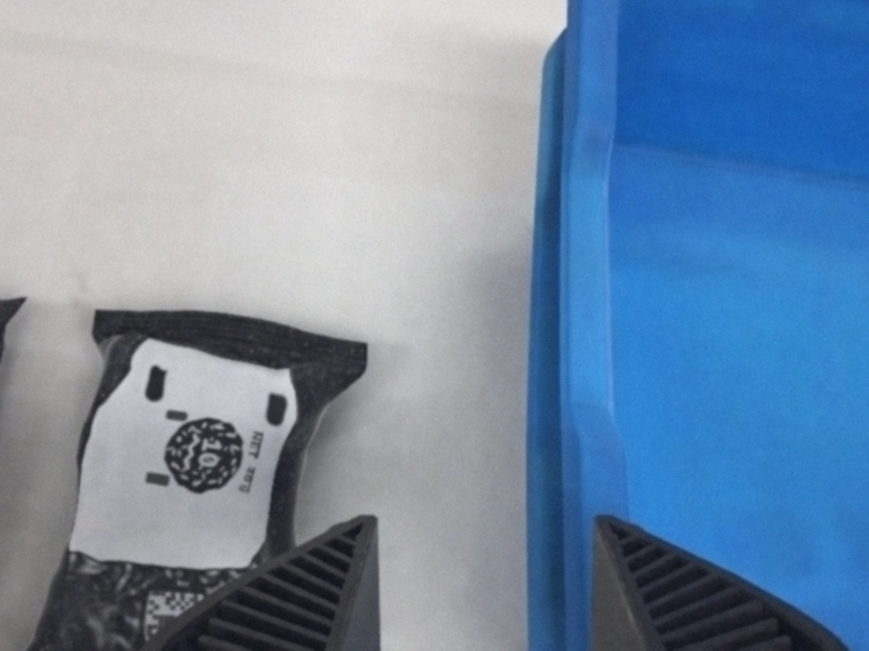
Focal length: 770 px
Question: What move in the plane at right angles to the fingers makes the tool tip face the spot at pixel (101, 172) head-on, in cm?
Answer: 14.3 centimeters to the left, 7.1 centimeters up.

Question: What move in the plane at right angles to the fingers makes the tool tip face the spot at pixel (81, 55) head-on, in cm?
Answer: 15.9 centimeters to the left, 11.7 centimeters up.

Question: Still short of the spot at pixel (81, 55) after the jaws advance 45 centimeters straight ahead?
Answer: No.

